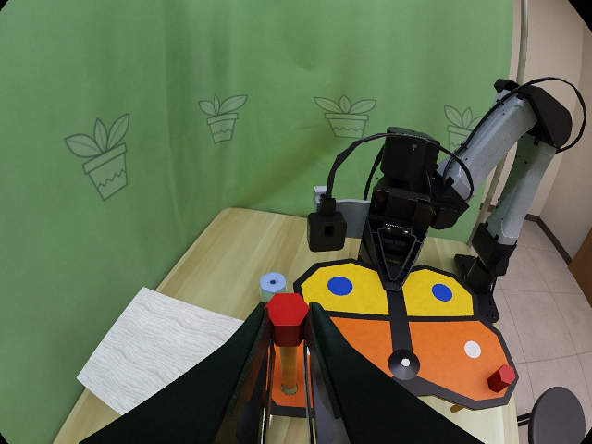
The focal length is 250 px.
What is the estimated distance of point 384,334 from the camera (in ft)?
0.536

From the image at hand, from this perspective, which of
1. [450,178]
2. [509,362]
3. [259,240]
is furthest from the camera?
[259,240]

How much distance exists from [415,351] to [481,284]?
0.397m

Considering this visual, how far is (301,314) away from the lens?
0.084 m

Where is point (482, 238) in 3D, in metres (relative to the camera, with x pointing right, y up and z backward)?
(0.354, -0.031, -0.384)

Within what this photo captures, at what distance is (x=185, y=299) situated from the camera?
1.452 feet

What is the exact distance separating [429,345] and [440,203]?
0.213 meters

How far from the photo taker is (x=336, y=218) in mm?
274

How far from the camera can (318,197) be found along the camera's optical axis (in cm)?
29.4

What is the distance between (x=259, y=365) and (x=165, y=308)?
1.031 ft

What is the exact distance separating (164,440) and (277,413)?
0.122 m

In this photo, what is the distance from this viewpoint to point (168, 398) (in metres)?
0.034

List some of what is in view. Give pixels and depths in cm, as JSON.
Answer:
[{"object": "pin", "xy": [290, 324], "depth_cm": 8.1}]

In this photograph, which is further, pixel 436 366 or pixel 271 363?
pixel 436 366

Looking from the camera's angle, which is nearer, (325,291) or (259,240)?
(325,291)

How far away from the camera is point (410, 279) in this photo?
209 millimetres

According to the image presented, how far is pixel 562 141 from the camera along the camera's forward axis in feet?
0.693

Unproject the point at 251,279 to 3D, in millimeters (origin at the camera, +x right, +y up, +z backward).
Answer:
(-91, -118, -495)
